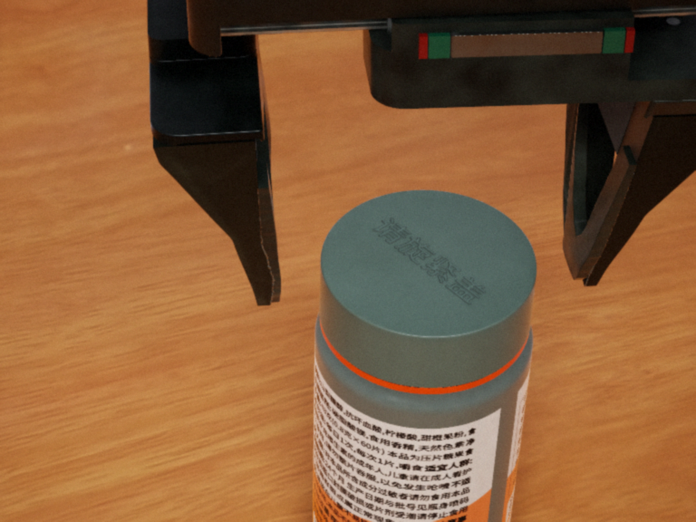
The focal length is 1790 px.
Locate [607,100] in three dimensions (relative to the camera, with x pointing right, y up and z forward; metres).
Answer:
(0.050, 0.031, 0.343)

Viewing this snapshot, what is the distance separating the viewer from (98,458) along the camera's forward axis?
50.7cm

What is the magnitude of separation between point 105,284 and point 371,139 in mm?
112

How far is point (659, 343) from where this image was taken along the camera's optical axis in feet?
1.787

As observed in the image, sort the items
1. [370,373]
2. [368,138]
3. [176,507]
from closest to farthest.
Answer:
[370,373] → [176,507] → [368,138]

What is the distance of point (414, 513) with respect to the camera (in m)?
0.438

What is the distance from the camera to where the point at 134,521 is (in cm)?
49.1

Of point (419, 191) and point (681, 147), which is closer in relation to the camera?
point (681, 147)

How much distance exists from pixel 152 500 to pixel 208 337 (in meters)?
0.065

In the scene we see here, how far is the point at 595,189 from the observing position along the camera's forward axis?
408 mm

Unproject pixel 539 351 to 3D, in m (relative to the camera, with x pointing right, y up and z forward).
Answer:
(0.058, -0.027, 0.541)

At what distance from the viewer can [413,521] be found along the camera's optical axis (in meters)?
0.440

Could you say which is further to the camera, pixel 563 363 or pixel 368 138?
pixel 368 138

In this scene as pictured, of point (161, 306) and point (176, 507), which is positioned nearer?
point (176, 507)

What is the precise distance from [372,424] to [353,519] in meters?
0.038

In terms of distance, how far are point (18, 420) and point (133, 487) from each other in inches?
1.69

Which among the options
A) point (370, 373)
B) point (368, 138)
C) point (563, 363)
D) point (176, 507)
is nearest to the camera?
point (370, 373)

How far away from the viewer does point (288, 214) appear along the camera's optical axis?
1.918ft

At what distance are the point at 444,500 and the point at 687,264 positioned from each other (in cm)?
17.0

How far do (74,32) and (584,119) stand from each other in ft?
0.986

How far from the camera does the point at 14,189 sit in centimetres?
59.1

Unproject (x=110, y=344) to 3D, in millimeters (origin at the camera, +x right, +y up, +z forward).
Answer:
(-72, -25, 540)

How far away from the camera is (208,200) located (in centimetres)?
36.3
